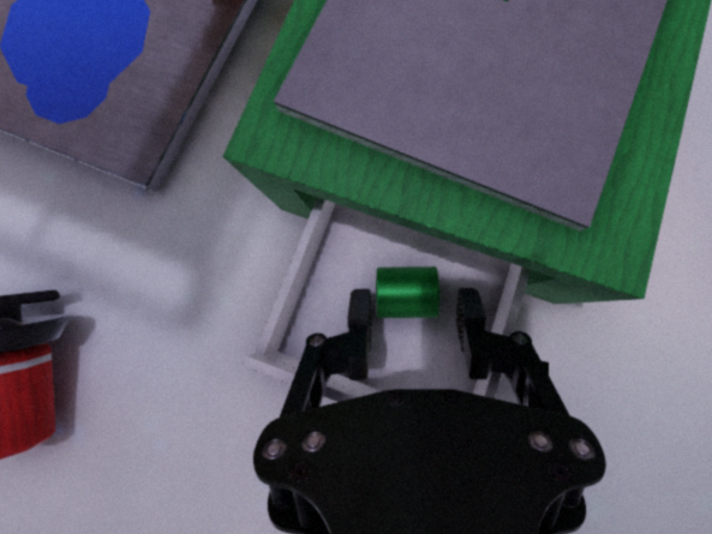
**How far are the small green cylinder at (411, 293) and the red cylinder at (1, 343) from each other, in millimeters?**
Straight line: 168 millimeters.

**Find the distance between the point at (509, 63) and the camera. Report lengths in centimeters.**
The camera is 12.8 centimeters from the point at (509, 63).

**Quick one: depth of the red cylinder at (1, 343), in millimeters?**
Estimated at 183 millimeters.

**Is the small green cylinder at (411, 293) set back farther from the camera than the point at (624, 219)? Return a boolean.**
True

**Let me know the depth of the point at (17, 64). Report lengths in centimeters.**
Somewhere near 22.9 centimeters.

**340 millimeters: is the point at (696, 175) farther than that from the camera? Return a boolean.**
False

